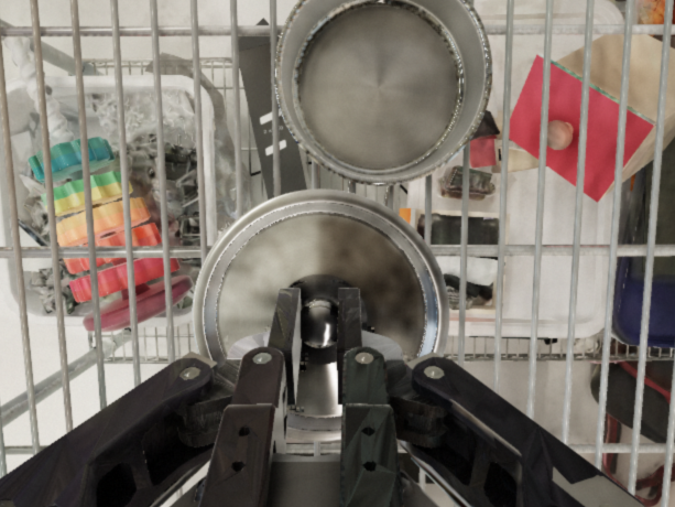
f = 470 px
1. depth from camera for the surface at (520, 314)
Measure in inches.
26.9 inches
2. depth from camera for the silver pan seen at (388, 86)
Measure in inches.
9.6 inches
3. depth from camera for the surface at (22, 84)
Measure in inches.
26.4 inches
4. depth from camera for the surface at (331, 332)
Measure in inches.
6.7 inches
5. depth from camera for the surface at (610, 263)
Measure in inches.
10.1 inches
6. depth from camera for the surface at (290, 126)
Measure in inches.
8.6 inches
